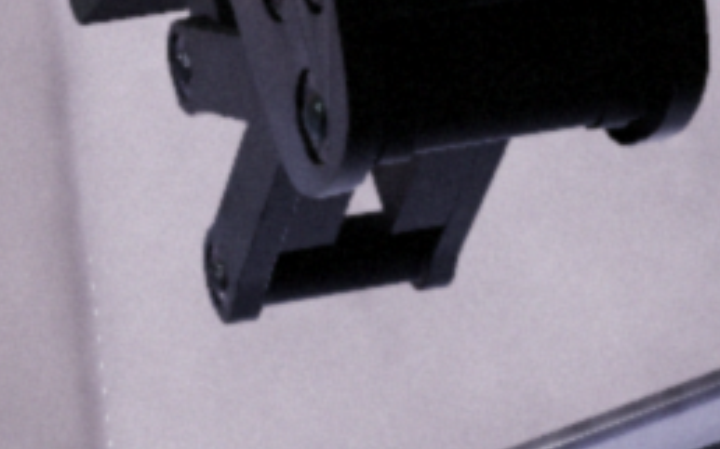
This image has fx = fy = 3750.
Quick one: depth of pixel (x=595, y=283)?
Answer:
Its depth is about 34.0 centimeters.
distance camera pixel (x=193, y=146)
Answer:
It's 37.2 centimeters away.
From this vantage point, how far off is pixel (x=707, y=316)?
Answer:
Roughly 33.3 centimeters.
I'd like to know the distance between pixel (x=182, y=271) and pixel (x=425, y=221).
Answer:
Roughly 9.0 centimeters.
